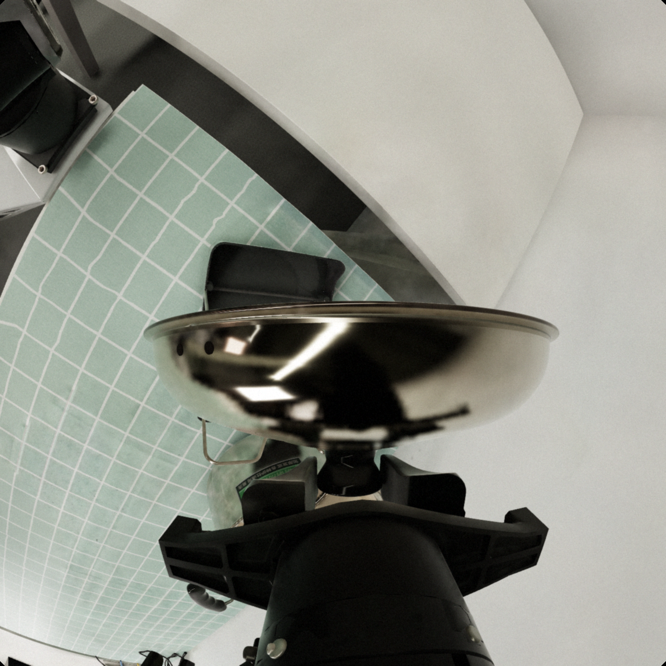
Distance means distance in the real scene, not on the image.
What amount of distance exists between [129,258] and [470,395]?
31.3 cm

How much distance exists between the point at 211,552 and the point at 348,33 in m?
0.485

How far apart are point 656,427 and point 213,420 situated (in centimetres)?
47.9

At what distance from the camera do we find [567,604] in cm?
21.0

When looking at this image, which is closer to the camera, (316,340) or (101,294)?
(316,340)

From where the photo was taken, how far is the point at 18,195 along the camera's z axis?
0.187 meters

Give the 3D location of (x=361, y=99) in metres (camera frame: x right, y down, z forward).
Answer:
(0.034, -0.279, 0.314)

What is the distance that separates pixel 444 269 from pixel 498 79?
1.231 ft

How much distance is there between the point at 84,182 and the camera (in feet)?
0.720

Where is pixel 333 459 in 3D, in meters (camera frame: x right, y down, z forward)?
(0.000, 0.065, 0.158)

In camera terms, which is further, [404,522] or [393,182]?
[393,182]

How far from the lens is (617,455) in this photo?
273 mm

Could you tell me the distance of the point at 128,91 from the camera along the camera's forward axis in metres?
0.666

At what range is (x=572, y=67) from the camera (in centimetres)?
45.9

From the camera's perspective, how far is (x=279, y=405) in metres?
0.083

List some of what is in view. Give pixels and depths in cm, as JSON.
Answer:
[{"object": "silver pot lid", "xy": [469, 365], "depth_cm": 7.9}]

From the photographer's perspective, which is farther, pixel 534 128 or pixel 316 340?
pixel 534 128

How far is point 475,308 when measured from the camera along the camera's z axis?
75mm
